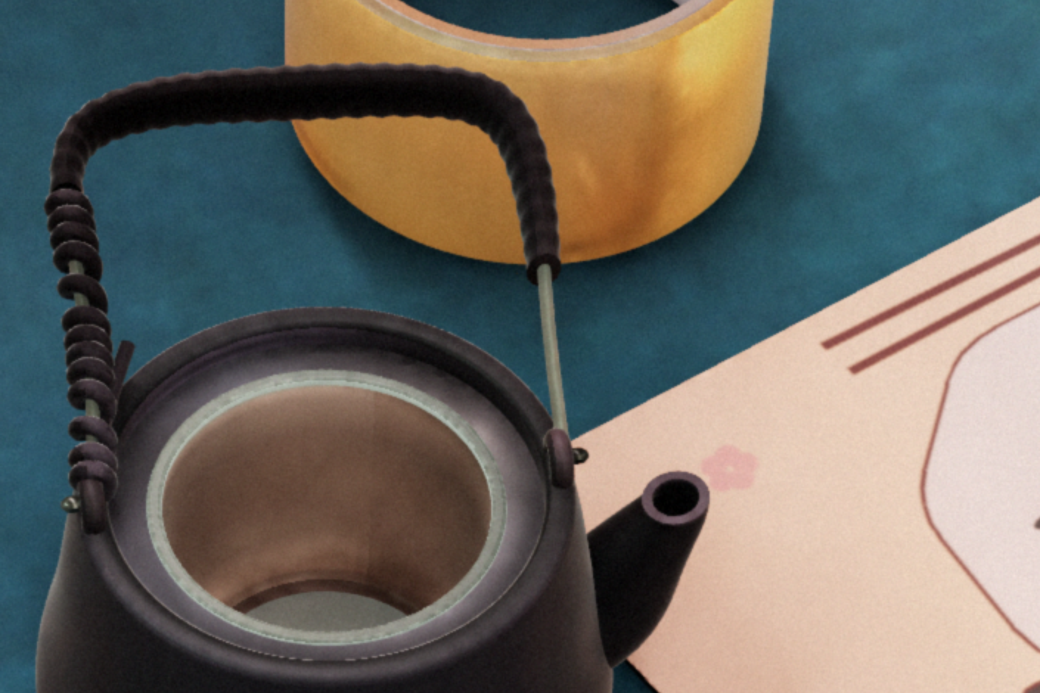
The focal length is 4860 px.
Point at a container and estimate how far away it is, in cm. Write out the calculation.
Location: (303, 471)
Edge pixels: (146, 507), (507, 507)
Apparent span = 507 - 146 = 361 px
Actual span ≈ 5.8 cm
Distance = focal length * actual span / apparent span = 4860 * 5.8 / 361 = 78.1 cm
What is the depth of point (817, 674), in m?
0.841
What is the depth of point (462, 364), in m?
0.797
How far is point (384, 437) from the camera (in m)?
0.806
